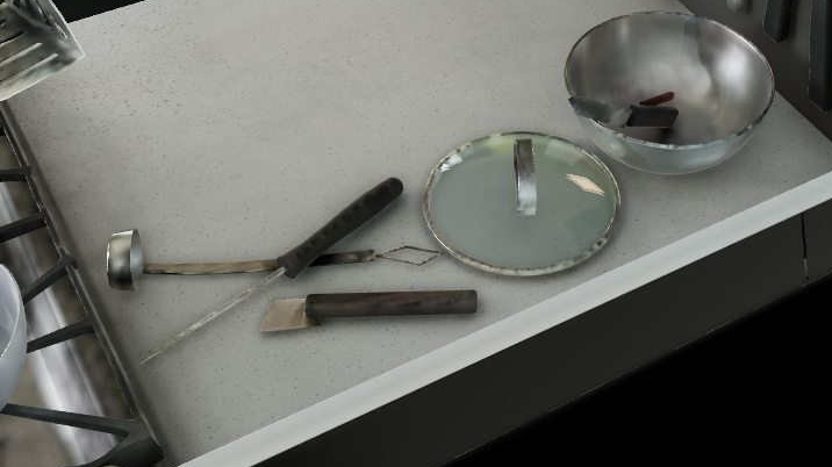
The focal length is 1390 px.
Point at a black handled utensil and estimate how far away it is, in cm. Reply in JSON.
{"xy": [303, 253], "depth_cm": 116.1}
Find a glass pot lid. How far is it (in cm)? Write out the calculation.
Position in the image: (515, 225)
Edge pixels: (422, 203), (620, 203)
Apparent size = 620 - 422 = 198 px
Real size: about 17.4 cm
Distance from the camera = focal length * real size / apparent size = 1390 * 17.4 / 198 = 122.2 cm
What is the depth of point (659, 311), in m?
1.090
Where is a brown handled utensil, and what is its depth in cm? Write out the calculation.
Position in the image: (417, 306)
Edge pixels: (266, 315), (477, 295)
Apparent size = sqrt((477 - 266)^2 + (315 - 295)^2) = 212 px
Real size: about 17.1 cm
Distance from the camera = focal length * real size / apparent size = 1390 * 17.1 / 212 = 112.1 cm
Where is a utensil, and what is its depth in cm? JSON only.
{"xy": [636, 113], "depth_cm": 126.6}
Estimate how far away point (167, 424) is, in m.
1.051
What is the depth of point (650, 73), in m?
1.376
